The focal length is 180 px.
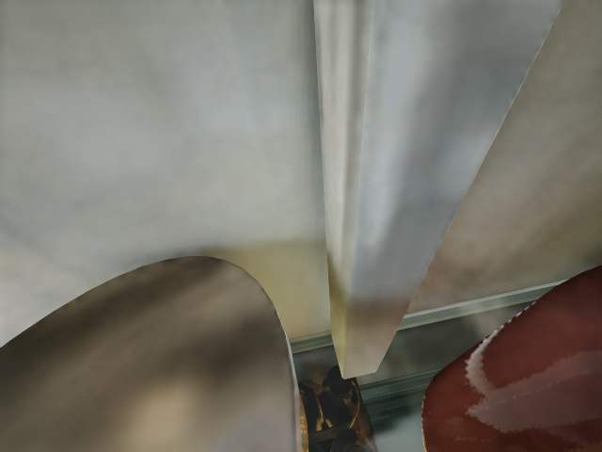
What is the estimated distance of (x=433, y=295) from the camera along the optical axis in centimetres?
16.0

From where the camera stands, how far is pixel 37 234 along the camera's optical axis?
0.07 m

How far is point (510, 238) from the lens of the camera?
12.3cm

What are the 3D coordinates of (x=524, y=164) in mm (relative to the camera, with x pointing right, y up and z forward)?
(109, 30, 86)

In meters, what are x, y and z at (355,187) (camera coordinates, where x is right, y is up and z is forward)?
(0.011, 0.008, 0.037)

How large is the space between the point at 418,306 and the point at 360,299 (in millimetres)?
149

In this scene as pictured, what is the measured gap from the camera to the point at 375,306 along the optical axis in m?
0.07

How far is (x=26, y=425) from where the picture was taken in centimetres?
4.4

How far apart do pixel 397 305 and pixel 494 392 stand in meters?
0.04

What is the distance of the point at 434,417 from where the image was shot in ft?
0.32

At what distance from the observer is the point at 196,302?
6.4cm

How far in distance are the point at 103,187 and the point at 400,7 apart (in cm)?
9.6

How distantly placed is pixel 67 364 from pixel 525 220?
228 mm

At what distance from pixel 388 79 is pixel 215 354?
0.237 ft

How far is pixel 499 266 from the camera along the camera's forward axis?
0.474 ft

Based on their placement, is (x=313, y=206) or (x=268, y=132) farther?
(x=313, y=206)

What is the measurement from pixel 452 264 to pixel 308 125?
0.15m

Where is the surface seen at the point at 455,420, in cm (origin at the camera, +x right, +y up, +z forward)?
(7.0, -8.7, 7.9)

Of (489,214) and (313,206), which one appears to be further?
(489,214)

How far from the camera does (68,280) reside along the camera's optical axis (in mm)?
89

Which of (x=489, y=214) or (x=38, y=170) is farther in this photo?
(x=489, y=214)

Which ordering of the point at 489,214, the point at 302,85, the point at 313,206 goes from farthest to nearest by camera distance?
the point at 489,214
the point at 313,206
the point at 302,85

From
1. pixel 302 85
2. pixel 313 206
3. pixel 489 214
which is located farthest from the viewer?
pixel 489 214
